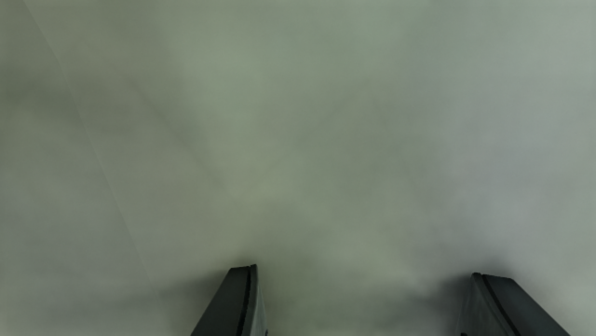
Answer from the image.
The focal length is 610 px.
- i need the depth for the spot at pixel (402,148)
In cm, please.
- The depth is 8.2cm.
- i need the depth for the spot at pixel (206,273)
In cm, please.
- The depth is 9.7cm.
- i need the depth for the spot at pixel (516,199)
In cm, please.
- The depth is 8.4cm.
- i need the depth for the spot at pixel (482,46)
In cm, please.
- The depth is 6.8cm.
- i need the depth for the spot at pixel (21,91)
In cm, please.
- The depth is 7.8cm.
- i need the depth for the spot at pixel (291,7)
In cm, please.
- The depth is 6.6cm.
